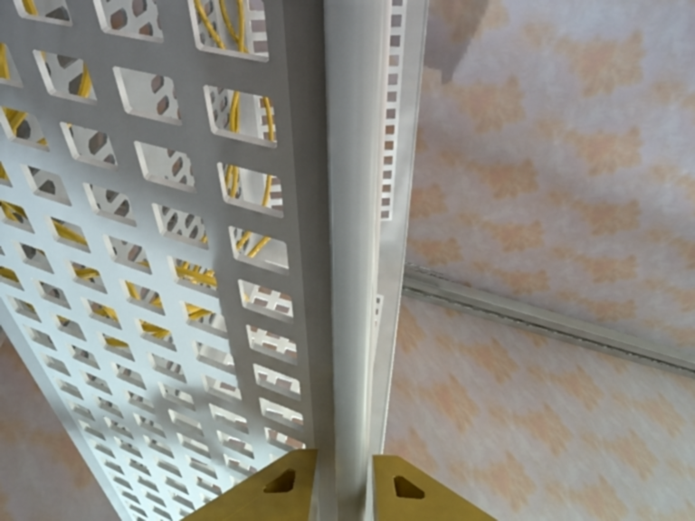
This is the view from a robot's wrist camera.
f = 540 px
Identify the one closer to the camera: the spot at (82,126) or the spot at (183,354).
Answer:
spot at (82,126)
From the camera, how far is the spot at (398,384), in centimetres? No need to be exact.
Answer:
63
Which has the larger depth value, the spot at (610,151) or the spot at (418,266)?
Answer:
spot at (418,266)
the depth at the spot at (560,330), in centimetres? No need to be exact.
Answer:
73
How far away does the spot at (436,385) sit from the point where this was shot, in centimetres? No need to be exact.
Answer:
65
